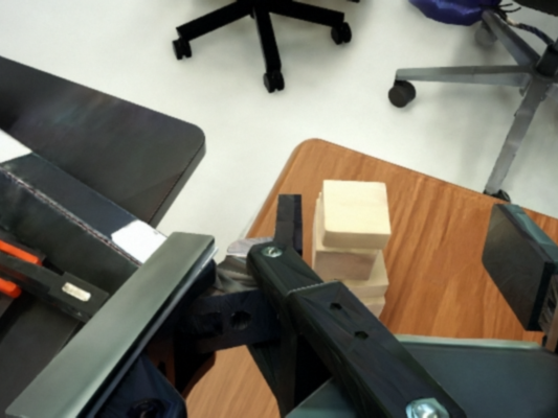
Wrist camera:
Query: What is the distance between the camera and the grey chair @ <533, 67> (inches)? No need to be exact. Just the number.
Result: 51
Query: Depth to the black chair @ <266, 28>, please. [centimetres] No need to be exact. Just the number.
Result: 147
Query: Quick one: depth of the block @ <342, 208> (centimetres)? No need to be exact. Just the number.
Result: 24
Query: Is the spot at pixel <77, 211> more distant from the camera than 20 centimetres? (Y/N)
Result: Y
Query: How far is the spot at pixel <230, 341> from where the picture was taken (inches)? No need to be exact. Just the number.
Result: 5
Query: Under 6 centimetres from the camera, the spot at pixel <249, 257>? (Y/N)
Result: N
